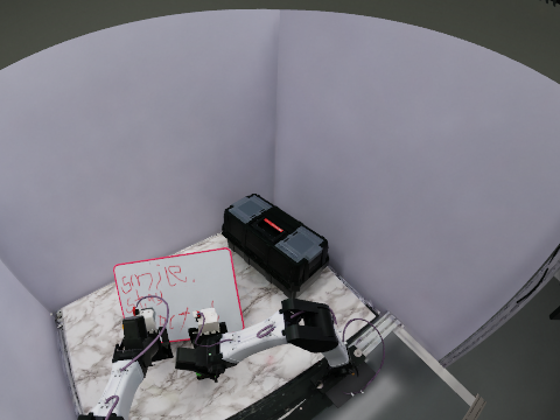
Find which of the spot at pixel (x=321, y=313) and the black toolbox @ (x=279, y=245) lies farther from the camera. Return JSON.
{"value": "black toolbox @ (x=279, y=245)"}
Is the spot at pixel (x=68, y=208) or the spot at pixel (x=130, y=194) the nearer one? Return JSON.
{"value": "spot at pixel (x=68, y=208)"}
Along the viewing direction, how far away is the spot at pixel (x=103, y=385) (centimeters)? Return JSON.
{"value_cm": 66.3}
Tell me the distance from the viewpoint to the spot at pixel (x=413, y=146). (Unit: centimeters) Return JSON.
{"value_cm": 65.7}
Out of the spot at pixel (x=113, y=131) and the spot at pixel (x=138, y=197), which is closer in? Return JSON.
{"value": "spot at pixel (x=113, y=131)"}
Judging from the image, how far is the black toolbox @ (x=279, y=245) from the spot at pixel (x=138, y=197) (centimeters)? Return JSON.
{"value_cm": 54.1}
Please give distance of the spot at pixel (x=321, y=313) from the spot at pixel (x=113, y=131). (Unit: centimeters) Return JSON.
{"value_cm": 78.9}
